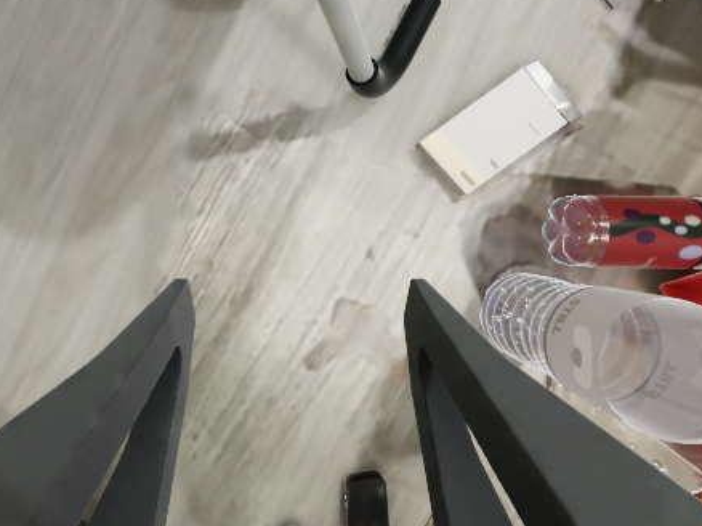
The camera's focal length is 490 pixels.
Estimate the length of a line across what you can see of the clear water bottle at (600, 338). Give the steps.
Physical span ≈ 5.8 cm
Endpoints: (589, 404), (609, 287)
Span in pixels = √((609 − 589)² + (404 − 287)²) = 119 px
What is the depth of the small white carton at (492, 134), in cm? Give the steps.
Physical span ≈ 10.7 cm
Endpoints: (439, 173), (559, 87)
Span in pixels = √((559 − 439)² + (173 − 87)²) = 148 px
Depth = focal length × physical span / span in pixels = 490 × 10.7 / 148 = 35.4 cm
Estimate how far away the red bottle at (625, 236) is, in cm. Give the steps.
Physical span ≈ 4.8 cm
Endpoints: (625, 196), (625, 267)
Span in pixels = 267 − 196 = 71 px
Depth = focal length × physical span / span in pixels = 490 × 4.8 / 71 = 33.1 cm
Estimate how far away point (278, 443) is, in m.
0.364
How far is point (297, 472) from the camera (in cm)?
36.4
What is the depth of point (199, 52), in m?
0.373
